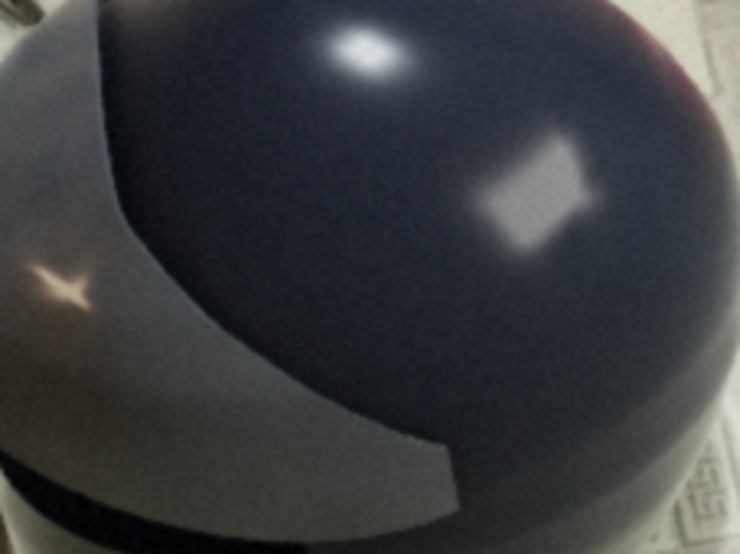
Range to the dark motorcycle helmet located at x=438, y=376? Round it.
about 204 cm
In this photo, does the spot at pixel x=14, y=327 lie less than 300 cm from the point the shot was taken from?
yes
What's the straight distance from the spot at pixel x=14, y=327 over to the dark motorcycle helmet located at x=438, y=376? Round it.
about 15 cm
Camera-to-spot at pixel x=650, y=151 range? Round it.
about 207 cm
